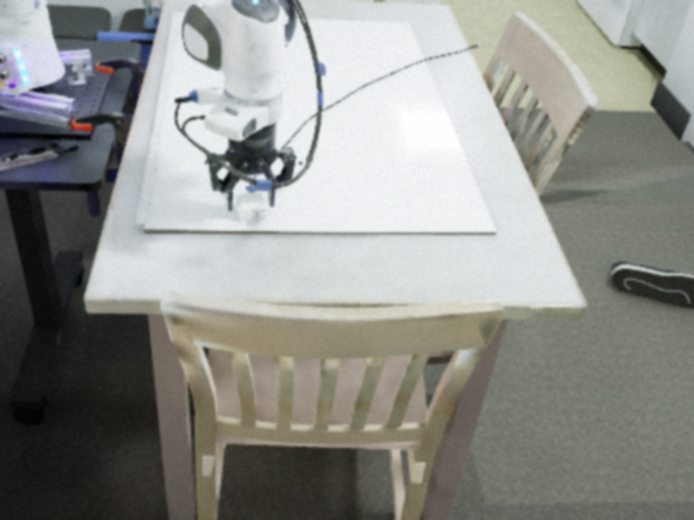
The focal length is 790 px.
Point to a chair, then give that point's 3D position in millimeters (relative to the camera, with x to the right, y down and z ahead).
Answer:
[249,386], at (-140, 181, 1119)

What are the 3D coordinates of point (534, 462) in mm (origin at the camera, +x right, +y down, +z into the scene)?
(454, 492, 1916)

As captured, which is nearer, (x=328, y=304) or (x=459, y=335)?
(x=459, y=335)

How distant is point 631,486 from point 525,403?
318mm

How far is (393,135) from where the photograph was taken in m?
1.567

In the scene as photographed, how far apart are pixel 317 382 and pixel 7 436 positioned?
2.822 ft

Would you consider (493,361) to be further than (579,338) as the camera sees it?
No

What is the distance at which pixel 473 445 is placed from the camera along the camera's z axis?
194.0 cm

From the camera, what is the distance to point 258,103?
3.737ft

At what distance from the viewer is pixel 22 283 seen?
88.45 inches

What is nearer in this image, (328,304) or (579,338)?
(328,304)

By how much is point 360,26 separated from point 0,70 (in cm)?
87.7

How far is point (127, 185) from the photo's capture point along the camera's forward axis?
53.67 inches

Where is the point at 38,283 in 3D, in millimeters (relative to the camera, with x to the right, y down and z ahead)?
(-749, 58, 1886)

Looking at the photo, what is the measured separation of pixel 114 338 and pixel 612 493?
132.1 centimetres

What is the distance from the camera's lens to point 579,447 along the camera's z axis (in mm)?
1966

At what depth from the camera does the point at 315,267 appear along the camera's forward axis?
1234mm

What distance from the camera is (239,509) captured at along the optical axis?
174.4cm
